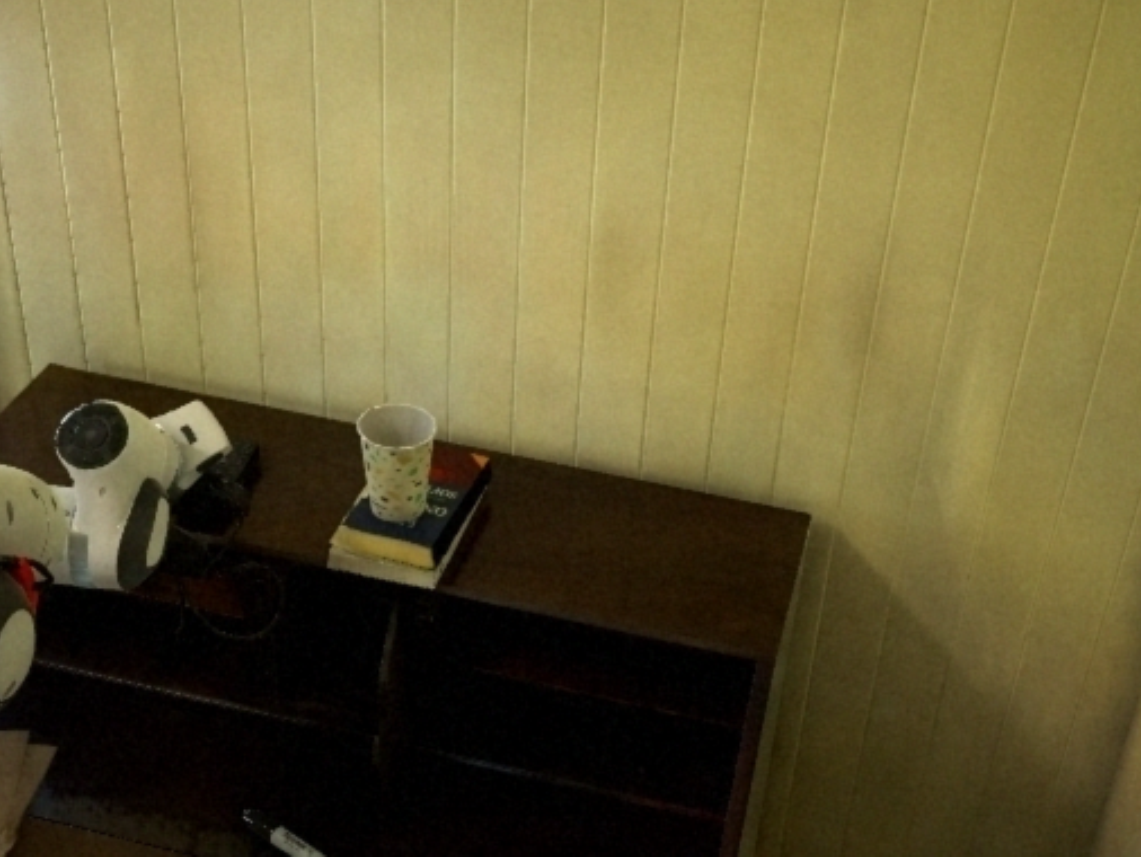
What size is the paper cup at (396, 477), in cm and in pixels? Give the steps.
Real size ≈ 13.0 cm
Edge pixels: (396, 404), (396, 520)
Size in pixels = 520 − 404 = 116 px
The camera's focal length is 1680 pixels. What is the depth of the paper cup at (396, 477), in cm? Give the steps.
Distance = focal length × real size / size in pixels = 1680 × 13.0 / 116 = 188.3 cm
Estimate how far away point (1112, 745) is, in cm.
213.8
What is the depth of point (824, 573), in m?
2.10
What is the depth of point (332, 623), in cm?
216.9
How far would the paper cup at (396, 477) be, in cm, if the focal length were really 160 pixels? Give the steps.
Distance = focal length × real size / size in pixels = 160 × 13.0 / 116 = 17.9 cm
